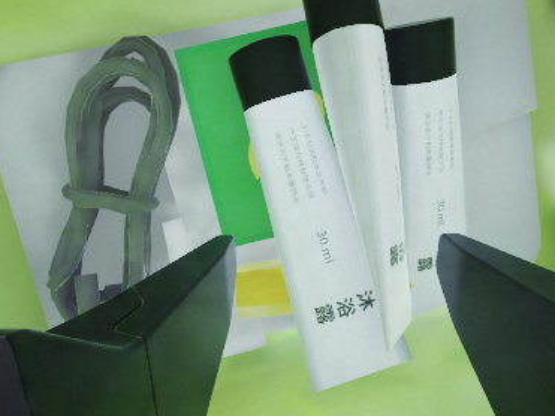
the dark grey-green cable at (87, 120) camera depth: 15 centimeters
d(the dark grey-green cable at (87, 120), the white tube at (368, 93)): 10 centimeters
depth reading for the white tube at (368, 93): 13 centimeters
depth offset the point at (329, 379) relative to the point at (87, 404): 11 centimeters
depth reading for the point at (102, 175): 17 centimeters
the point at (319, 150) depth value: 14 centimeters
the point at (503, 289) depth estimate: 8 centimeters
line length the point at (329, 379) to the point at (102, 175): 11 centimeters
